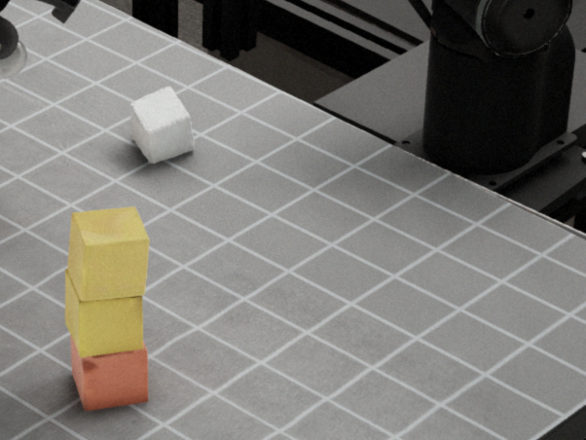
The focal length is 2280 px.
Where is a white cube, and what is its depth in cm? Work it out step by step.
Pixel: (170, 134)
Edge pixels: (150, 94), (172, 157)
Apparent size = √((172 − 150)² + (157 − 94)²) = 67 px
Physical size ≈ 4.3 cm
Distance = focal length × physical size / apparent size = 2280 × 4.3 / 67 = 146.3 cm
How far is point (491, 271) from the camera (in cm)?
132.5
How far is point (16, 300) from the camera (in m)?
1.308
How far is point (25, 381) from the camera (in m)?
1.246
